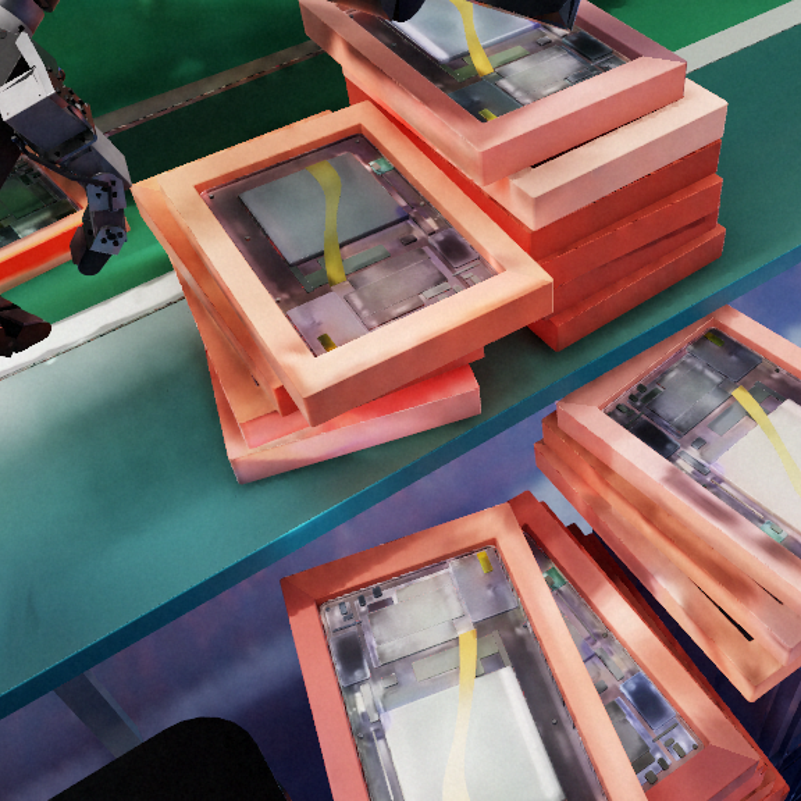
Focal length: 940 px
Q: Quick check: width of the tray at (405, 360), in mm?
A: roughly 223 mm
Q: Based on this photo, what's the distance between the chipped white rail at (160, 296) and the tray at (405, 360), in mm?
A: About 385 mm.
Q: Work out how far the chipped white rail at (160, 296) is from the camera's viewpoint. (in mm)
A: Looks like 968 mm.
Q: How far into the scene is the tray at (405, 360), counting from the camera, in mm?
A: It's 711 mm away.
